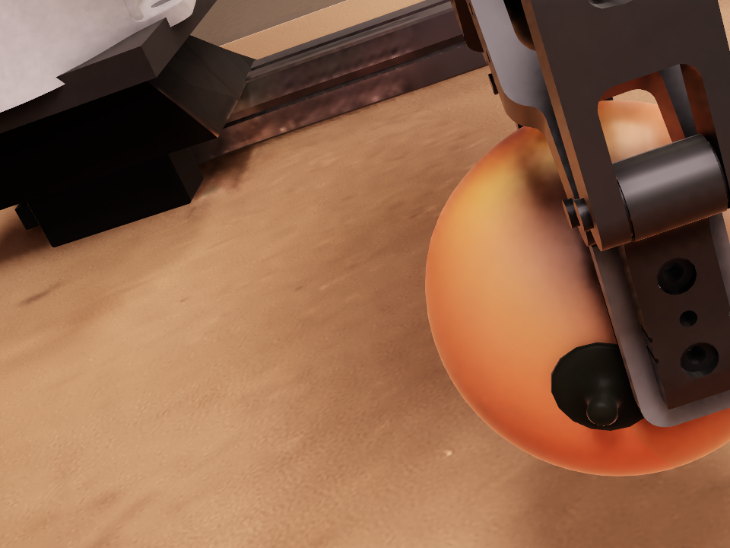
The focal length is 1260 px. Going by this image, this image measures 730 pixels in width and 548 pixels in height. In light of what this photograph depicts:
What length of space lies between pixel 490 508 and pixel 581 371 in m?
0.162

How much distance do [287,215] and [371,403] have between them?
0.711ft

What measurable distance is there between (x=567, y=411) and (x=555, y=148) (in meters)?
0.054

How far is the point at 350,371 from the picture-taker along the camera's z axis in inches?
19.14

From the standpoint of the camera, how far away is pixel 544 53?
17.3cm

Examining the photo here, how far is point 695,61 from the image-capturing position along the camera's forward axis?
172mm

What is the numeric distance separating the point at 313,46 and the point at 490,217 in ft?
1.796

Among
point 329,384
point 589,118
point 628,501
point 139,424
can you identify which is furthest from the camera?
point 139,424

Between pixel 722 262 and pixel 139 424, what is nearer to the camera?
pixel 722 262

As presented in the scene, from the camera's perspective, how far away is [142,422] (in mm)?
517

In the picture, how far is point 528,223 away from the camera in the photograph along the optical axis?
233mm

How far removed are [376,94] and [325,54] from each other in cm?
3.9

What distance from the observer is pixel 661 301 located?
0.673 feet

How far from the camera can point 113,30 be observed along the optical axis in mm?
656

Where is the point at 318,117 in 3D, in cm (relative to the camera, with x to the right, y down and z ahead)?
(-2.8, -9.5, 76.6)

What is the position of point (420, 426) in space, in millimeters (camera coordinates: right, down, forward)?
(19, 52, 433)

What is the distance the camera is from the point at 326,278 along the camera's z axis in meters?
0.570

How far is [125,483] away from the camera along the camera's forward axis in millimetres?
479

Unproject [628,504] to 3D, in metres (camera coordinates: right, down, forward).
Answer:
(0.075, 0.065, 0.356)

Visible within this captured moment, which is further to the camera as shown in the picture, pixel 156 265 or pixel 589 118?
pixel 156 265

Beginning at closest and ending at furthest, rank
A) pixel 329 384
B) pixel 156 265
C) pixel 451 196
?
1. pixel 451 196
2. pixel 329 384
3. pixel 156 265

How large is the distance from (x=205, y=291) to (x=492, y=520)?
0.271m

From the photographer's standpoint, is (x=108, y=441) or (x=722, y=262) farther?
(x=108, y=441)
